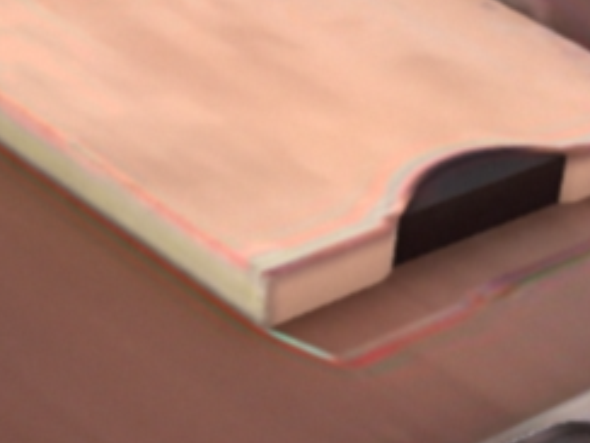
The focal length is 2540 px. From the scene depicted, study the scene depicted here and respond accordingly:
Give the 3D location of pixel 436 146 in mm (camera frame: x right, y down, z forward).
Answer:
(56, -30, 1003)

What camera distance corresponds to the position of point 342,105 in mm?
1024

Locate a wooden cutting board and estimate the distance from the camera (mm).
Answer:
[327, 156], 987 mm

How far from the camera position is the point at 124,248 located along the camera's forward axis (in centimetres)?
95.9

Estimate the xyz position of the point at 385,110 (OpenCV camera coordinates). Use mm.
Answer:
(37, -45, 1025)

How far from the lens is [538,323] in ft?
3.097

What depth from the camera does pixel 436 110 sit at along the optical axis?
102.9 cm

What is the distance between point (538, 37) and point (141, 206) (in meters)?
0.227

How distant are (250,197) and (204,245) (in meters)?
0.033

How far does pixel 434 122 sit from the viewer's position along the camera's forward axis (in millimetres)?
1020

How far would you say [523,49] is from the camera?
1084 mm

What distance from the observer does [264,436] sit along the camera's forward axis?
865 millimetres

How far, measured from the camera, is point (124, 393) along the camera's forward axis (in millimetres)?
878
